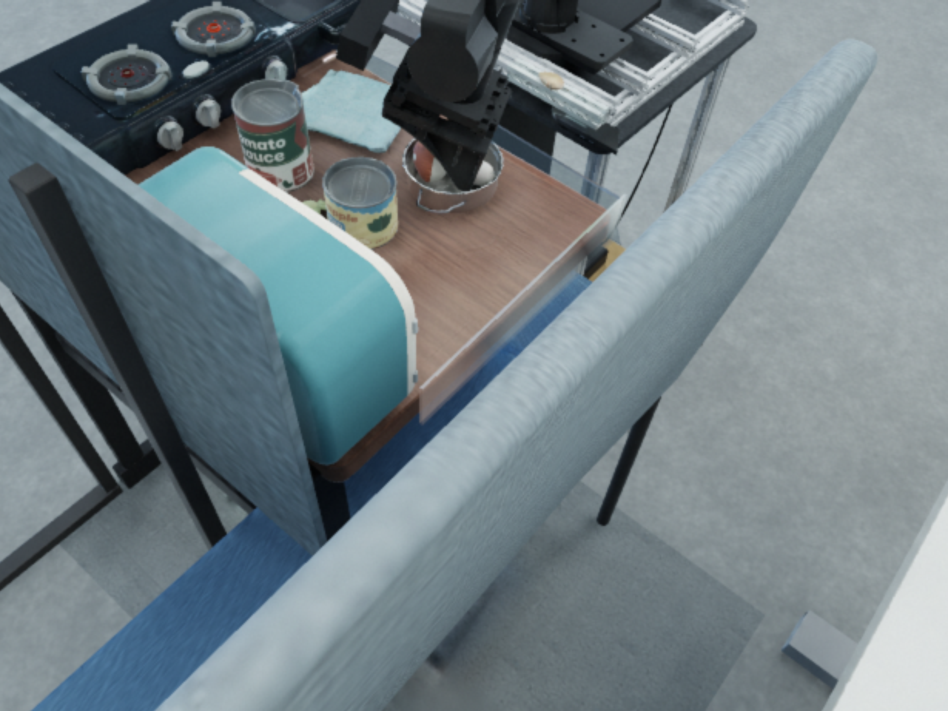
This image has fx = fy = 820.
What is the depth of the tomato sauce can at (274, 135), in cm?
77.2
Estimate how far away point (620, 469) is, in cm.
122.5
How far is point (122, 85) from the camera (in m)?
0.816
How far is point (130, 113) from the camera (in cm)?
79.7
